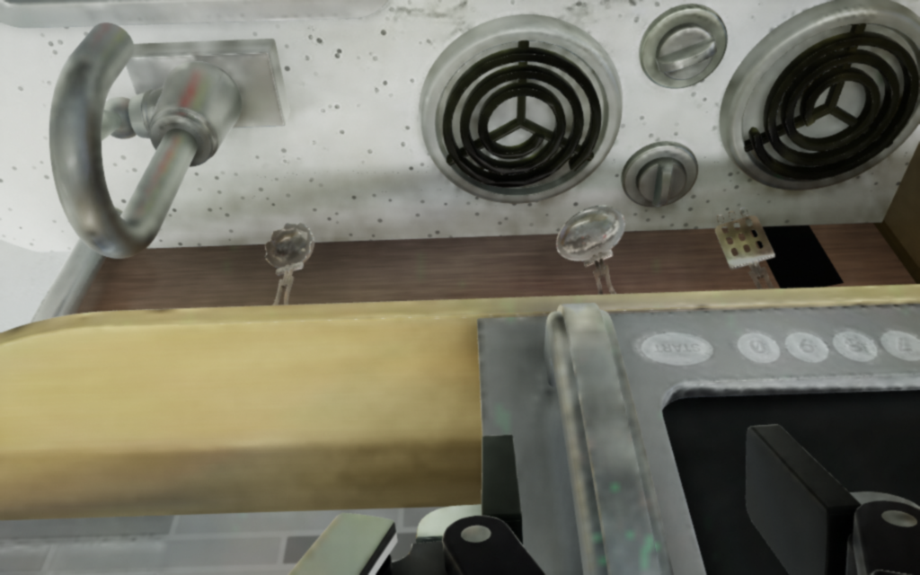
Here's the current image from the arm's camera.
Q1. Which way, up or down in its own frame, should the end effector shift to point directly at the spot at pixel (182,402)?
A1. down

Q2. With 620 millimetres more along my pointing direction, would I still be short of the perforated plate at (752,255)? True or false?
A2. false

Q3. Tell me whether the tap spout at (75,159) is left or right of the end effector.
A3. left

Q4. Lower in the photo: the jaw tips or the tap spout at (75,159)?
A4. the jaw tips

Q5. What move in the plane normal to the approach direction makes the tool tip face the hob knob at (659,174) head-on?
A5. right by 95 millimetres, up by 37 millimetres

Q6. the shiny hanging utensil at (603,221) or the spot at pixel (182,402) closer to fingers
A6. the spot at pixel (182,402)

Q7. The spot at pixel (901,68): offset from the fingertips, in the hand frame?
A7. right by 239 millimetres, up by 106 millimetres, forward by 333 millimetres

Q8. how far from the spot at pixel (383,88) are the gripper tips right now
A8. 362 millimetres

